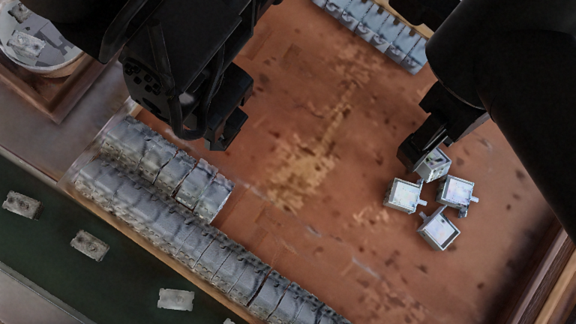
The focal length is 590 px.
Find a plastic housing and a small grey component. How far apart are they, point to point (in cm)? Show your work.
Plastic housing: pixel (408, 43), depth ≈ 69.8 cm
Small grey component: pixel (36, 207), depth ≈ 71.5 cm
Gap across the image ≈ 49.1 cm
Depth gap = 71.5 − 69.8 = 1.7 cm
Total distance = √(gap across the image² + depth gap²) = √(49.1² + 1.7²) = 49.1 cm
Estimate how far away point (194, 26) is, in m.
0.345
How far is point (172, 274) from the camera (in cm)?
75.0
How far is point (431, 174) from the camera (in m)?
0.665
